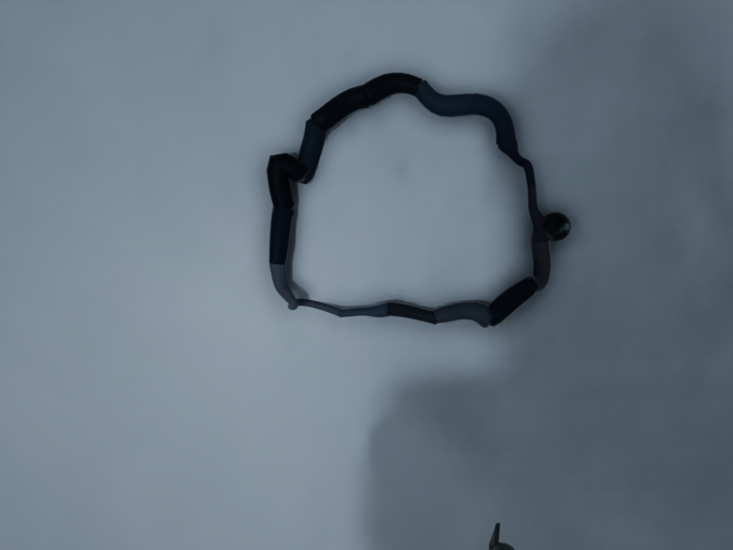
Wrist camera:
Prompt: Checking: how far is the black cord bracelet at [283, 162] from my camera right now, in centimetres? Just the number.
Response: 12.6

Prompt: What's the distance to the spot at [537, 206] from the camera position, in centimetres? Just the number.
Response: 12.9

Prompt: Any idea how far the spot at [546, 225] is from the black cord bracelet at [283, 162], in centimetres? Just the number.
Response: 7.3

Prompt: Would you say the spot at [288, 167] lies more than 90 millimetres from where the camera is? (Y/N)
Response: Y.

